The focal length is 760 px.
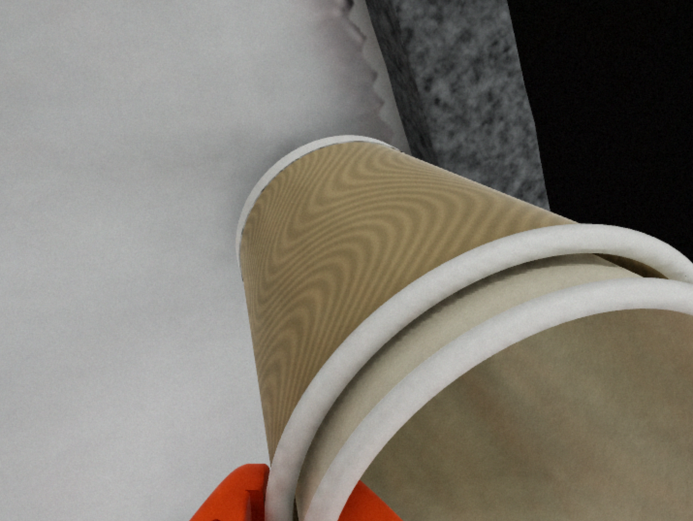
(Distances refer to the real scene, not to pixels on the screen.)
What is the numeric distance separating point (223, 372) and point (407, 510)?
92 millimetres

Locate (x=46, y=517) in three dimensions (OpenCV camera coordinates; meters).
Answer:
(-0.090, 0.077, 0.228)

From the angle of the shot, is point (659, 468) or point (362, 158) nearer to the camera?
point (659, 468)

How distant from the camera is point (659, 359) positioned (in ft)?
0.448

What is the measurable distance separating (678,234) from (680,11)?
0.409 metres

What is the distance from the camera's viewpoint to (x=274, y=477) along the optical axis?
10.7cm

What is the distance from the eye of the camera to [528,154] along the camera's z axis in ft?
0.713

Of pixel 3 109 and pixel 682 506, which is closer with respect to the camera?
pixel 682 506

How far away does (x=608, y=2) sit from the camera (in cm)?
109.8

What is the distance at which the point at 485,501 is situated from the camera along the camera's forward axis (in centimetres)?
15.8

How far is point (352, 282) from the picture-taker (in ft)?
0.382

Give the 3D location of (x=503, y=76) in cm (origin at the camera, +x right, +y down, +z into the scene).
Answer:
(4.2, -4.9, 20.3)

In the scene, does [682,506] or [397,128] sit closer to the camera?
[682,506]

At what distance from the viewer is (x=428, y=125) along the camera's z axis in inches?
7.88

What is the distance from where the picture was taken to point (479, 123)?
0.206 m

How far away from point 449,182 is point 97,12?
0.093 meters

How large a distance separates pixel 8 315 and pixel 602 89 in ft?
3.654
